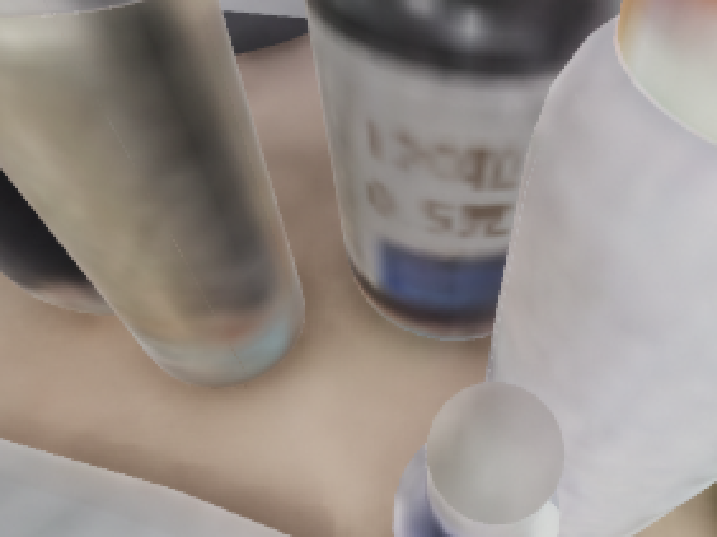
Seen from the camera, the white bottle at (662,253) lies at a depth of 1.1 inches.
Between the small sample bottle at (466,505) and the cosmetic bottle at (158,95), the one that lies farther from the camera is the cosmetic bottle.
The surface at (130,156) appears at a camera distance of 3.0 inches.
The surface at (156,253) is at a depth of 3.5 inches.
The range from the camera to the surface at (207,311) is 4.1 inches.
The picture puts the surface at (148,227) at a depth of 3.4 inches.
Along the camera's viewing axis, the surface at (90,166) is 3.0 inches out.
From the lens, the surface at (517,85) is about 2.6 inches away.
